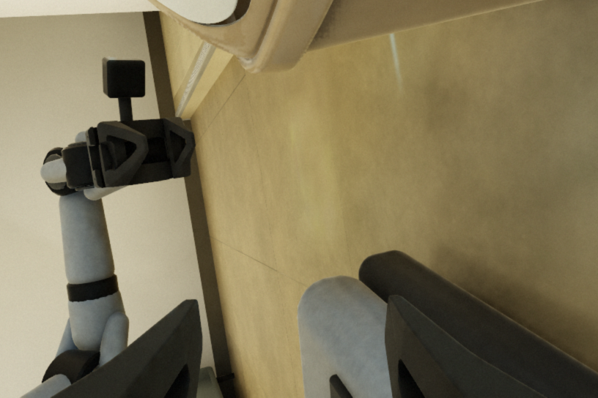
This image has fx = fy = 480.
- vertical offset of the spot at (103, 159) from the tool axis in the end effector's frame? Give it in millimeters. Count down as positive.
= 110
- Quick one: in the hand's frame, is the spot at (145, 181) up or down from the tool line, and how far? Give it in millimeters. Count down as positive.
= 143
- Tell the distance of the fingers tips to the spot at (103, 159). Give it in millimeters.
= 427
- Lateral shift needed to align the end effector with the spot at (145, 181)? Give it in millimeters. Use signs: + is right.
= -161
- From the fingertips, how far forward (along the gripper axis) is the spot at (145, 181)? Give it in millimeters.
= 379
